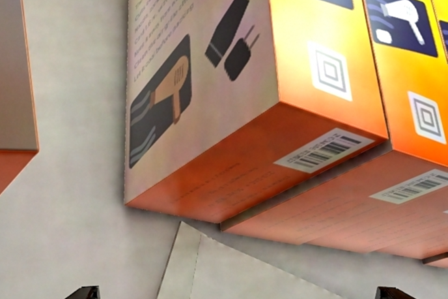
Is the target, pixel (374, 66), left or right of where the fingers are? Reply in plain English.
To line up with pixel (374, 66), the gripper must shift right.
distance left right from fingers to pixel (68, 175)? Round it. Reply in plain English.
Measured sideways from the fingers, the position of pixel (68, 175) is 7 cm to the left.
How far apart are the fingertips and the orange box at (237, 88)? Round it. Reply in plain English.
The gap from the gripper tips to the orange box at (237, 88) is around 11 cm.
